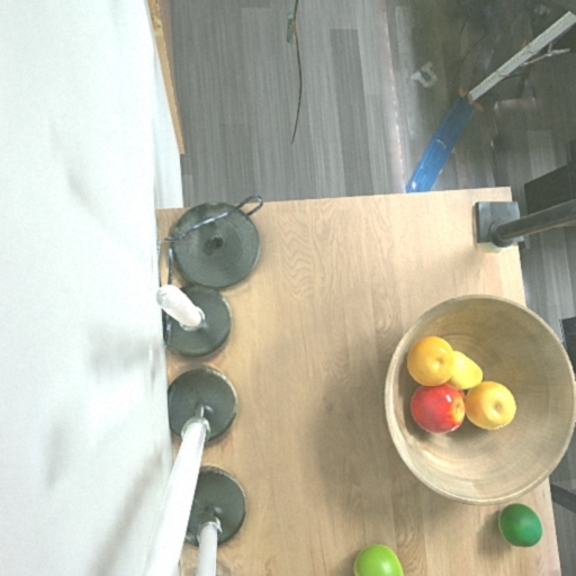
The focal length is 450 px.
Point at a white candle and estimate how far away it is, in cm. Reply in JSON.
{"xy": [168, 293], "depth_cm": 27.0}
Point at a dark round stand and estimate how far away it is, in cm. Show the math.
Position in the image: (199, 392)
Edge pixels: (167, 408), (237, 403)
Span in pixels = √((237 − 167)² + (408 − 403)²) = 70 px
Physical span ≈ 10.9 cm
Depth = focal length × physical span ÷ span in pixels = 450 × 10.9 ÷ 70 = 70.1 cm
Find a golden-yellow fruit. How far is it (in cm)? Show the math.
Position in the image: (424, 363)
Edge pixels: (430, 336), (430, 385)
Span in pixels = 385 − 336 = 49 px
Physical span ≈ 7.6 cm
Depth = focal length × physical span ÷ span in pixels = 450 × 7.6 ÷ 49 = 69.8 cm
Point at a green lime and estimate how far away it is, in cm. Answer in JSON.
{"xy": [529, 533], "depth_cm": 73.4}
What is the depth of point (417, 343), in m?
0.72
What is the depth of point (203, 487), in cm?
71.6
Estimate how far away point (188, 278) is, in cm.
73.2
